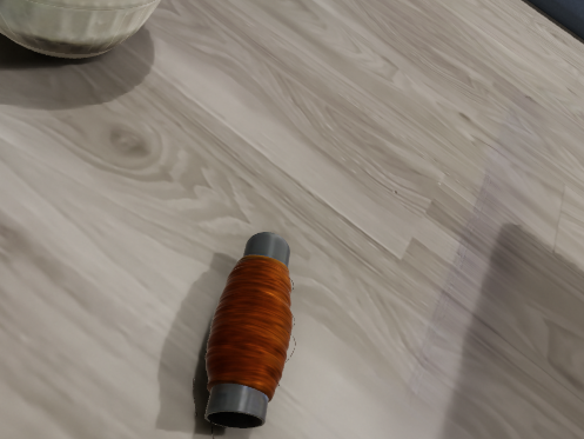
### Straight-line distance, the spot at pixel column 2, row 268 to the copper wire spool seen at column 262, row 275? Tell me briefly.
Straight line: 15.3cm.

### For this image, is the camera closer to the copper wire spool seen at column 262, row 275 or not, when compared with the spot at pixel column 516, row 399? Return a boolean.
True

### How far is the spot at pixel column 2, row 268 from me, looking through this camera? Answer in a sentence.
It's 25.0cm away.

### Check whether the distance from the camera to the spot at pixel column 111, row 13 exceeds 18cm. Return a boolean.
True

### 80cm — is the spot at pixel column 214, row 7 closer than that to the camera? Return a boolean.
True

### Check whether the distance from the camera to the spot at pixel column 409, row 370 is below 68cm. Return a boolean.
True

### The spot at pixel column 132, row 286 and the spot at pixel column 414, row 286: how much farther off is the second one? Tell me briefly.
by 8.7cm

